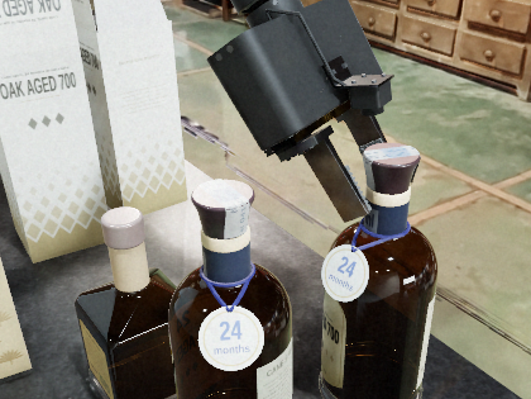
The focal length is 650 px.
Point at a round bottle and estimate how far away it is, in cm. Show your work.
Location: (395, 305)
Edge pixels: (323, 303), (433, 306)
Size in pixels = √((433 - 323)² + (306 - 303)²) = 110 px
Real size ≈ 9.0 cm
Distance from the camera = focal length · real size / size in pixels = 650 · 9.0 / 110 = 53.2 cm
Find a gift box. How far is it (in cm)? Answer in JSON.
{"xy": [30, 89], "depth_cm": 70.1}
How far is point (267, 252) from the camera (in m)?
0.815
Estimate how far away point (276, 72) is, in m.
0.428
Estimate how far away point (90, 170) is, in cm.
78.0
